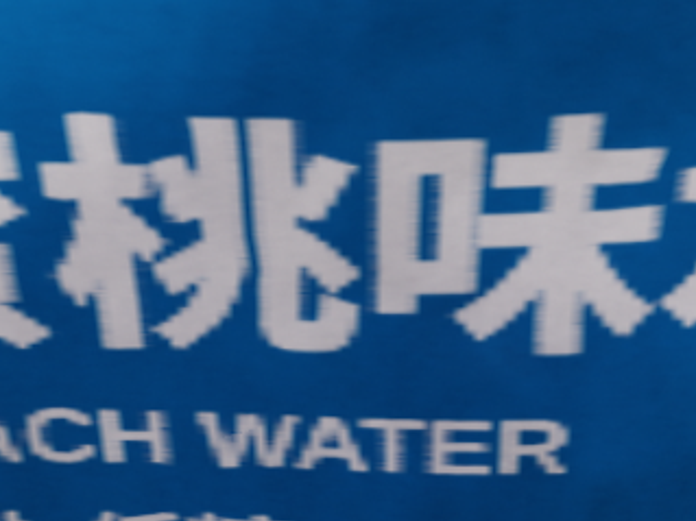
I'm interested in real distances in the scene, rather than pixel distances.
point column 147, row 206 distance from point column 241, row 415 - 1.2 cm
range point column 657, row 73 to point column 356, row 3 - 1.2 cm
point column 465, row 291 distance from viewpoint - 7.9 cm
